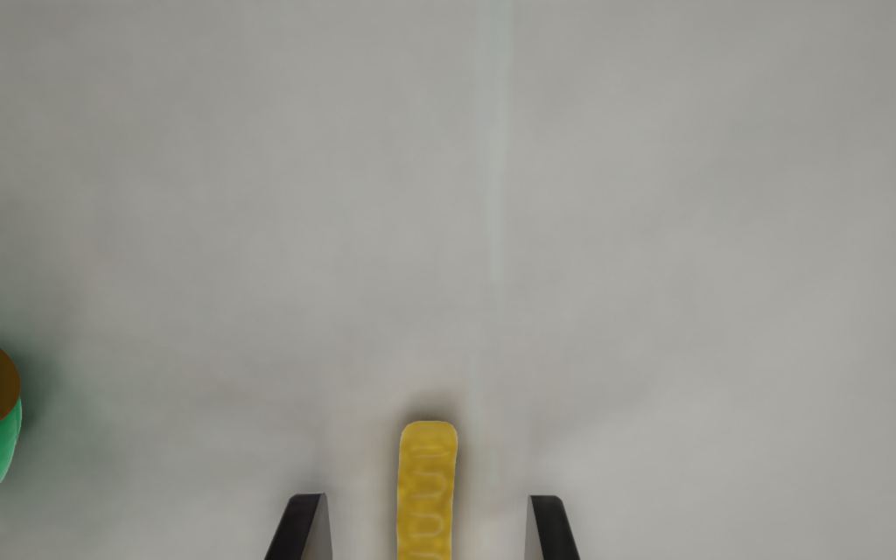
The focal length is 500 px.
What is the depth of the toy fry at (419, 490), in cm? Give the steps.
Actual span: about 1.2 cm
Opposite edges: (397, 489), (453, 492)
Span in pixels = sqrt((453 - 397)^2 + (492 - 489)^2) = 56 px
Distance from the camera = focal length * actual span / span in pixels = 500 * 1.2 / 56 = 10.7 cm
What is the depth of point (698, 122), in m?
0.097
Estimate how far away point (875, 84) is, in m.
0.095
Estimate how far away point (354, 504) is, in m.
0.120
